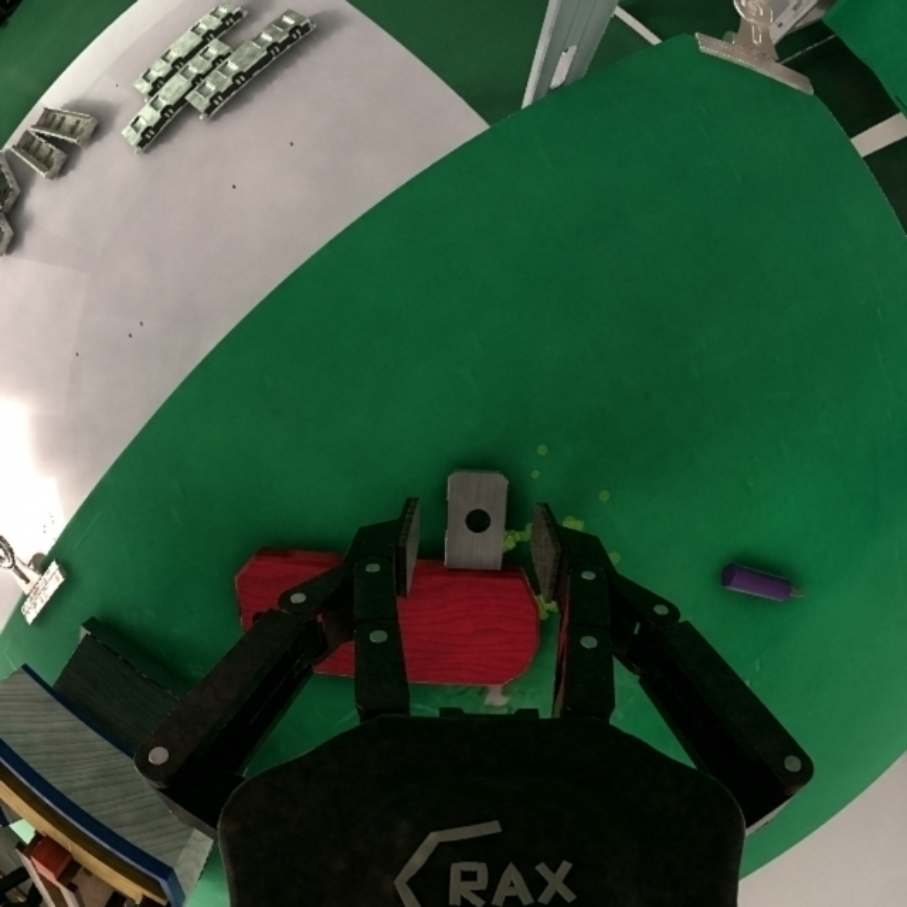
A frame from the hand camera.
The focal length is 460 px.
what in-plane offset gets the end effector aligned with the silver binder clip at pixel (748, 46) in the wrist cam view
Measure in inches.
5.8 in to the right, then 9.3 in up.

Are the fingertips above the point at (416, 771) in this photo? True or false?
True.

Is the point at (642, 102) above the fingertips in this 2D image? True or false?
True.

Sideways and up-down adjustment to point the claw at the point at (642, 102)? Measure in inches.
3.0 in to the right, then 7.0 in up.

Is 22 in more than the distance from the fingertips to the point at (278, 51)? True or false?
True.

